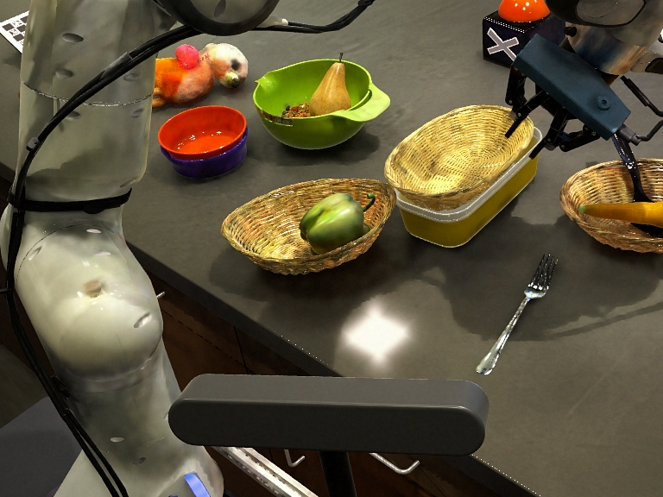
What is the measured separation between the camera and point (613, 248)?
1.218 metres

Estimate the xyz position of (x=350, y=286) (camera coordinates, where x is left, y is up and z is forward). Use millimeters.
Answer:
(-25, -50, 1235)

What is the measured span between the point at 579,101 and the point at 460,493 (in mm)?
462

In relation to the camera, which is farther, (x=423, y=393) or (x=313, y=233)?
(x=313, y=233)

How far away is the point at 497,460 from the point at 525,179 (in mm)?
481

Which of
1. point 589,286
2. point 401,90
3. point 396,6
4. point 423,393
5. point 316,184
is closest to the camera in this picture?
point 423,393

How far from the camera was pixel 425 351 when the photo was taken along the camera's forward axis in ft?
3.681

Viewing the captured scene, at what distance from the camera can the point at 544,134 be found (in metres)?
1.452

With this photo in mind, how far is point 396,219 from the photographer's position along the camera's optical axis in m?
1.335

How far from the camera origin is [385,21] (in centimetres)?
184.7

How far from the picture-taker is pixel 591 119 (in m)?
0.996

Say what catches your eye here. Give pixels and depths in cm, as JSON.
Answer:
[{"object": "orange bowl", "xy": [210, 123], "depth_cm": 155.5}, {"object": "green bowl", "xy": [276, 97], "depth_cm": 156.0}, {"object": "metal fork", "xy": [483, 368], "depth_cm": 108.4}, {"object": "wicker basket", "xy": [447, 141], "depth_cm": 134.1}]

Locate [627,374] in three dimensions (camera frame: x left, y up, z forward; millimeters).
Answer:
(-329, -141, 1046)

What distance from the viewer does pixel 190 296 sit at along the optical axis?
1325mm

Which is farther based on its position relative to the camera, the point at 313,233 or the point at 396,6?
the point at 396,6

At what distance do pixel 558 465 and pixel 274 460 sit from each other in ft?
2.046

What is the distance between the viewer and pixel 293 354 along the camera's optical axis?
3.866 feet

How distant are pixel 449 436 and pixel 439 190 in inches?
31.78
